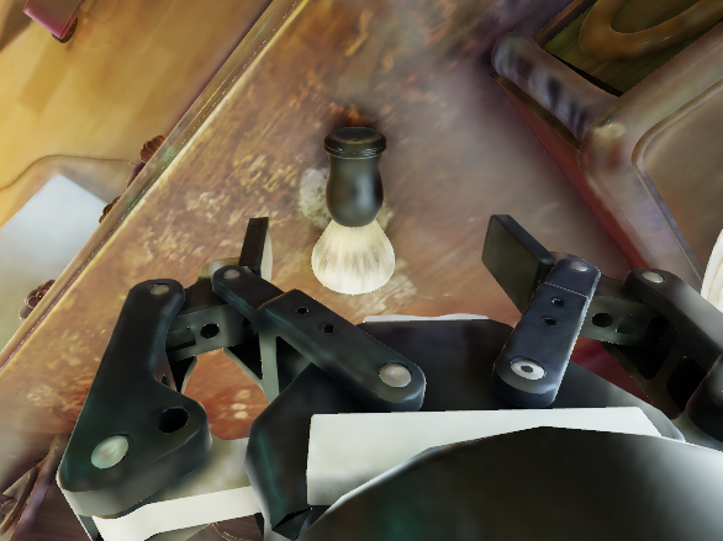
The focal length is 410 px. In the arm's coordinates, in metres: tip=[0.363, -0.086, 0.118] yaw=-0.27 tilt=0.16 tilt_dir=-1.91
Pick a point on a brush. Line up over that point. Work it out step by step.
Brush: at (357, 231)
Where the gripper would land: (358, 158)
Error right in the picture: about 0.002 m
Error up in the picture: about -0.050 m
Picture right, in the arm's axes = (cos(yaw), sin(yaw)) = (cos(-0.27), sin(-0.27)) = (0.964, -0.267)
Picture up, in the arm's axes = (-sin(yaw), cos(yaw)) = (0.267, 0.964)
Move = error right * picture right + error up * picture up = 0.002 * (0.964, -0.267) + (-0.050) * (0.267, 0.964) = (-0.011, -0.049) m
New position = tip + move = (0.363, -0.086) + (-0.011, -0.049) = (0.352, -0.135) m
Length of the move = sqrt((-0.011)^2 + (-0.049)^2) = 0.050 m
Lined up already (within 0.02 m)? 0.050 >= 0.02, so no
